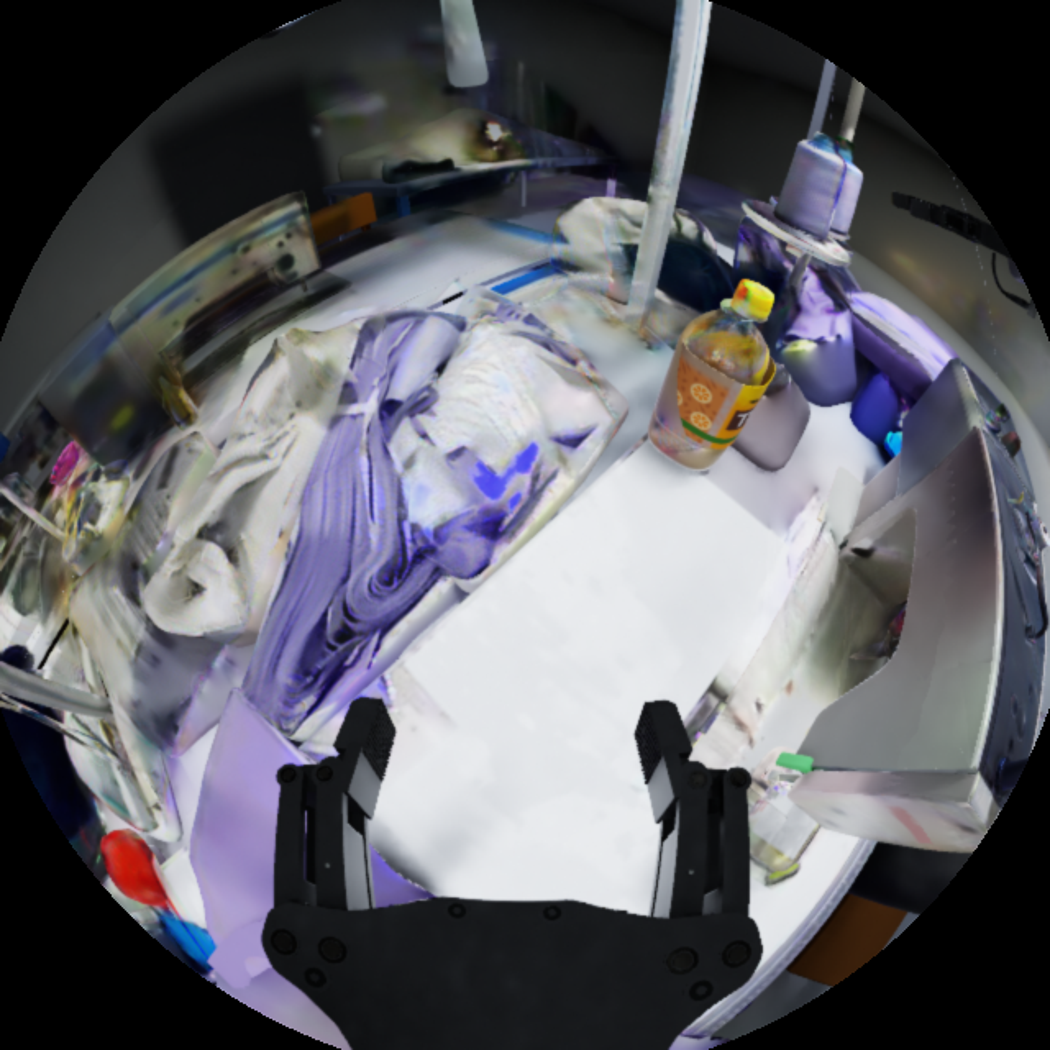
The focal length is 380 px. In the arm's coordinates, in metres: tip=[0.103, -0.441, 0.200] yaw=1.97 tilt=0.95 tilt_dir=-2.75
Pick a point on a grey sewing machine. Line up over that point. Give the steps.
Grey sewing machine: pixel (952, 524)
Going straight down, the gripper lands at: (519, 714)
Error right in the image ≈ 0.307 m
Error up in the image ≈ 0.072 m
Image right, in the arm's axes = (cos(yaw), sin(yaw)) = (cos(1.97), sin(1.97)) = (-0.389, 0.921)
Image up, in the arm's axes = (-sin(yaw), cos(yaw)) = (-0.921, -0.389)
Move = error right × image right + error up × image up = 0.307 × (-0.389, 0.921) + 0.072 × (-0.921, -0.389) = (-0.186, 0.255) m
Goal = tip + move = (0.103, -0.441) + (-0.186, 0.255) = (-0.083, -0.186) m
Length of the move = √((-0.186)² + 0.255²) = 0.316 m
Lined up to begin with (within 0.02 m)? 0.316 ≥ 0.02, so no
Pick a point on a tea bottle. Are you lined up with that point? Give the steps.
Tea bottle: pixel (717, 345)
Going straight down, the gripper lands at: (519, 714)
Error right in the image ≈ 0.166 m
Error up in the image ≈ 0.261 m
Image right, in the arm's axes = (cos(yaw), sin(yaw)) = (cos(1.97), sin(1.97)) = (-0.389, 0.921)
Image up, in the arm's axes = (-sin(yaw), cos(yaw)) = (-0.921, -0.389)
Move = error right × image right + error up × image up = 0.166 × (-0.389, 0.921) + 0.261 × (-0.921, -0.389) = (-0.305, 0.051) m
Goal = tip + move = (0.103, -0.441) + (-0.305, 0.051) = (-0.202, -0.390) m
Length of the move = √((-0.305)² + 0.051²) = 0.309 m
Lined up (within 0.02 m)? 0.309 ≥ 0.02, so no
